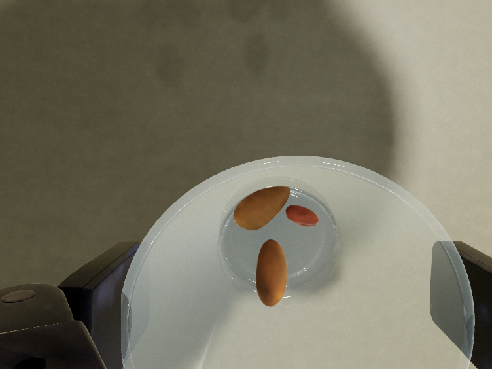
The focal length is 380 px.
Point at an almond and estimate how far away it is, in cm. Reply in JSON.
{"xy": [272, 287], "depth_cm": 14.2}
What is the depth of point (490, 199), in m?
0.21
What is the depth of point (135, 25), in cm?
19.6
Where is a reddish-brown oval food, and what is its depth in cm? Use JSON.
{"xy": [310, 219], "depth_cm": 13.9}
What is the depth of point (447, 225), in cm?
21.0
